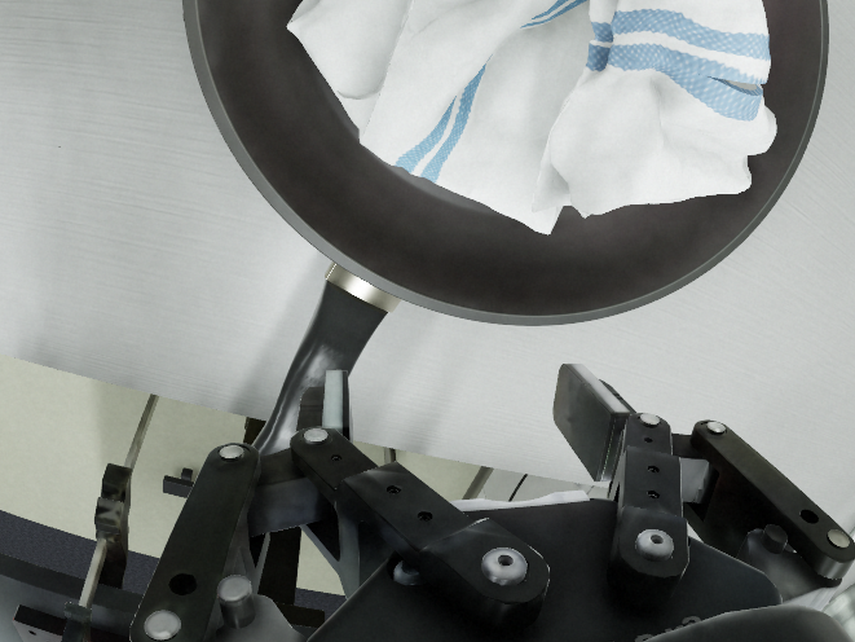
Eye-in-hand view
lateral gap from the gripper to the white blue striped towel at (x=655, y=95): 0.081 m right.
Euclidean distance to point (x=38, y=260) from fingertips: 0.278 m.
TCP lateral offset to point (x=659, y=189): 0.099 m right.
Fingers up or down in cam image for point (x=659, y=189): Up.
jaw tips to point (x=659, y=189) forward along the gripper's axis: 0.046 m.
